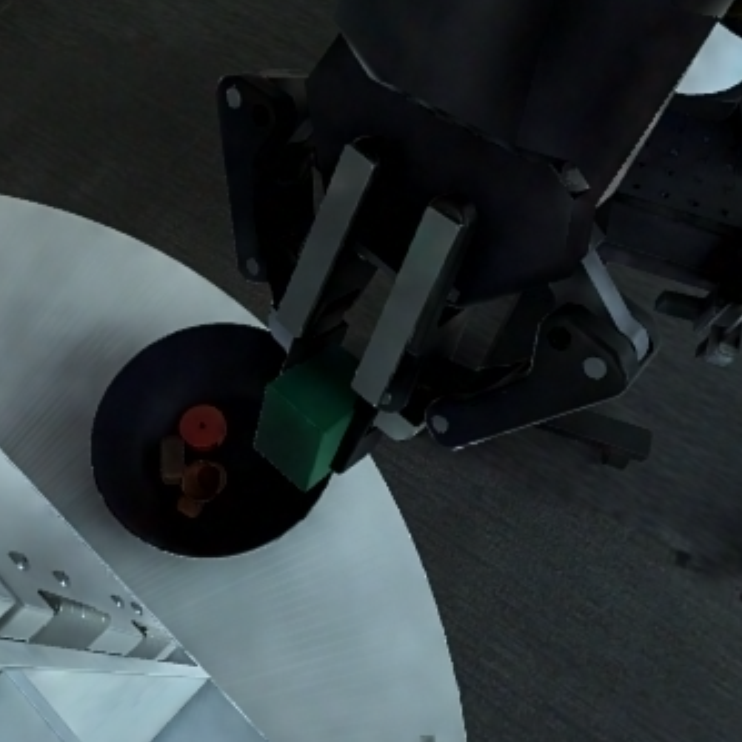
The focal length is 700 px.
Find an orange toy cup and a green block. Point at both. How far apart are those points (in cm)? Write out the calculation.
Orange toy cup: pixel (212, 480), depth ≈ 52.5 cm
Green block: pixel (323, 412), depth ≈ 20.6 cm
Offset across the image ≈ 12.9 cm
Depth offset = 52.5 − 20.6 = 31.9 cm
Straight-line distance = √(offset across the image² + depth offset²) = √(12.9² + 31.9²) = 34.4 cm
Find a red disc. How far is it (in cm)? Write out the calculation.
Position in the image: (192, 436)
Edge pixels: (179, 427), (226, 427)
Apparent span = 226 − 179 = 47 px
Physical span ≈ 3.5 cm
Depth = focal length × physical span ÷ apparent span = 700 × 3.5 ÷ 47 = 52.1 cm
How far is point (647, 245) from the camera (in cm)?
59.2
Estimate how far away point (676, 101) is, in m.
0.631
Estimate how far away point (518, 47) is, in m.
0.120
